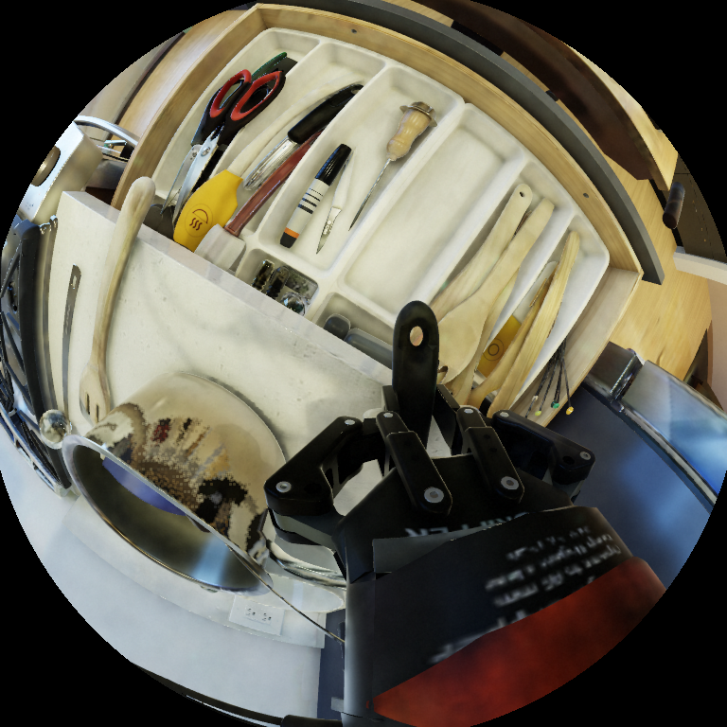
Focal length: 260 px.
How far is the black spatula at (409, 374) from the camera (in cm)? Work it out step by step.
Actual size ~ 2.7 cm
Edge pixels: (391, 374), (437, 374)
Apparent size = 437 - 391 = 46 px
Depth = focal length * actual size / apparent size = 260 * 2.7 / 46 = 15.3 cm
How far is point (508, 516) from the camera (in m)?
0.061
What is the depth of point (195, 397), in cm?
14.1
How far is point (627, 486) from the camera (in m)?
0.152
